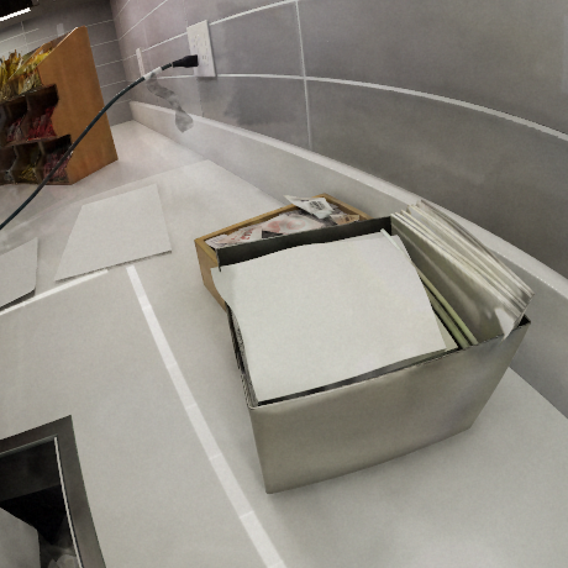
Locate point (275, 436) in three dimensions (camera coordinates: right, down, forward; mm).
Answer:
(-3, 75, 167)

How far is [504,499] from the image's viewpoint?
0.633 feet

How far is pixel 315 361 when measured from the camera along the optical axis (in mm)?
172

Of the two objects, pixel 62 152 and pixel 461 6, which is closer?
pixel 461 6

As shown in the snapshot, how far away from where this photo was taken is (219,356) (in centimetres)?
31.9

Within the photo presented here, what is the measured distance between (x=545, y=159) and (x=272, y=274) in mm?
219

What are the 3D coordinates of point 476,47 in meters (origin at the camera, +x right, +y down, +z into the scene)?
(0.154, -0.178, 0.209)

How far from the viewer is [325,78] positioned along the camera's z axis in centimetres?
37.3

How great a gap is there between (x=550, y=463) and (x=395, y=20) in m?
0.389

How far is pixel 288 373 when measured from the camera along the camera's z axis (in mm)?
169

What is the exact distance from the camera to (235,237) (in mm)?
361

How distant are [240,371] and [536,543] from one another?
280mm

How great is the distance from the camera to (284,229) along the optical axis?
0.372m

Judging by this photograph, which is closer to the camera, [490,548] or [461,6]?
[490,548]

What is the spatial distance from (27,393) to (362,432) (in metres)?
0.308

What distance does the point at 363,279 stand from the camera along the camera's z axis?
0.221 meters

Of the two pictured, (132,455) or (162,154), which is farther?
(162,154)

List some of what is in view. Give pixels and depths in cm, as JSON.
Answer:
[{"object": "wooden condiment packet organizer", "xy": [30, 96], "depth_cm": 71.2}, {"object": "white paper sheet", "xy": [10, 284], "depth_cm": 42.8}, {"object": "twisted grey strip", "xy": [173, 100], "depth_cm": 65.6}, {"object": "steel napkin holder", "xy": [308, 448], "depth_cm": 18.4}]
